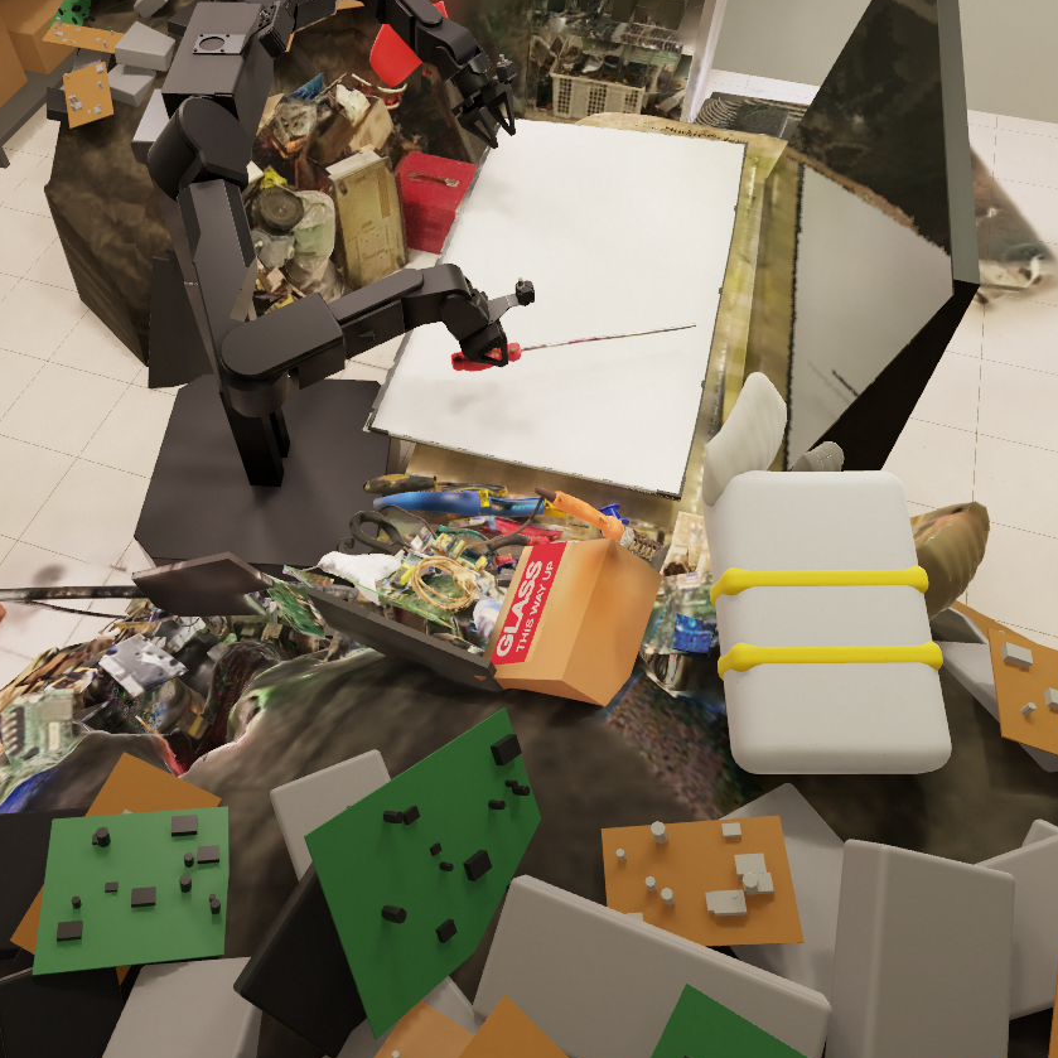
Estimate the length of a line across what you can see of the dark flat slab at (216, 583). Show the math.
Real size ≈ 18.7 cm
Opposite edges: (137, 586), (274, 582)
Apparent size = sqrt((274 - 137)^2 + (586 - 582)^2) = 137 px
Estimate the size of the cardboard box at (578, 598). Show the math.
Real size ≈ 17.9 cm
Opposite edges: (547, 693), (598, 539)
Apparent size = sqrt((598 - 547)^2 + (693 - 539)^2) = 162 px
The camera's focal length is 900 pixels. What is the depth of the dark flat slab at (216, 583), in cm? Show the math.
Distance from the camera = focal length * real size / apparent size = 900 * 18.7 / 137 = 122.8 cm
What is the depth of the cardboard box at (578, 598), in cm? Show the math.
Distance from the camera = focal length * real size / apparent size = 900 * 17.9 / 162 = 99.4 cm
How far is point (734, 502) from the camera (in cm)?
91.9
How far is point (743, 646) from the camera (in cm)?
87.3
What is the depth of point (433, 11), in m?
1.63
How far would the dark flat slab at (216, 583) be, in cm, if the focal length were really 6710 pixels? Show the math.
Distance from the camera = focal length * real size / apparent size = 6710 * 18.7 / 137 = 915.9 cm
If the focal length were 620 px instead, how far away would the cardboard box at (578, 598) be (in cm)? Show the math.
Distance from the camera = focal length * real size / apparent size = 620 * 17.9 / 162 = 68.5 cm
